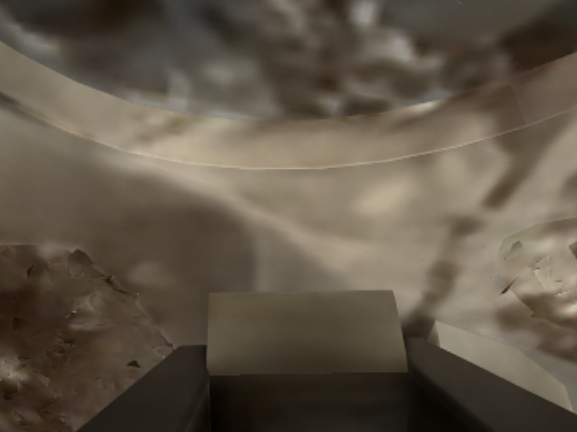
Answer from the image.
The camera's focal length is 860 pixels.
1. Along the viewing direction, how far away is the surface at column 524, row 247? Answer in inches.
5.0 inches.
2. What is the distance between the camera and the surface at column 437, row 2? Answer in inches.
4.5 inches.
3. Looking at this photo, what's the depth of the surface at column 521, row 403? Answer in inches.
3.3 inches.
